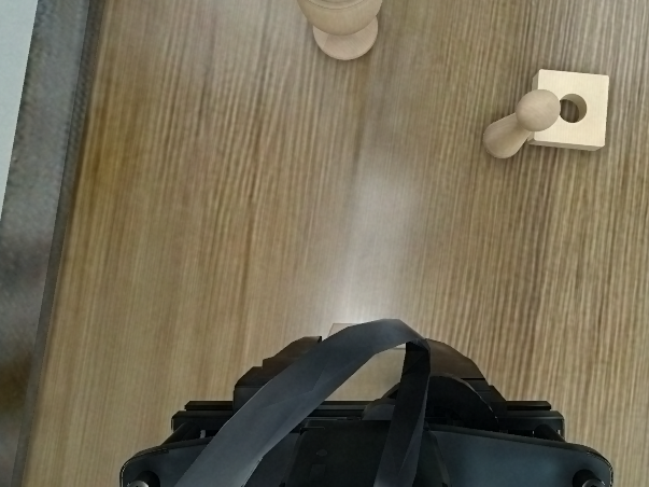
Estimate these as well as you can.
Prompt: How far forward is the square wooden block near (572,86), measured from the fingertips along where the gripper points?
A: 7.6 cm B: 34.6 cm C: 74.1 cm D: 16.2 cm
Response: A: 7.6 cm

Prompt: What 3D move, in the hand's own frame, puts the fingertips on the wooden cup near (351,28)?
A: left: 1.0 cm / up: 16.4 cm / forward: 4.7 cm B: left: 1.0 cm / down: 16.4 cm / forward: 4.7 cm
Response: A: left: 1.0 cm / up: 16.4 cm / forward: 4.7 cm

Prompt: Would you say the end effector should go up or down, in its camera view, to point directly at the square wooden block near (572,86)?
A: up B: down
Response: A: up

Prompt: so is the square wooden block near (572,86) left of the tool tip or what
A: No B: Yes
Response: A: No

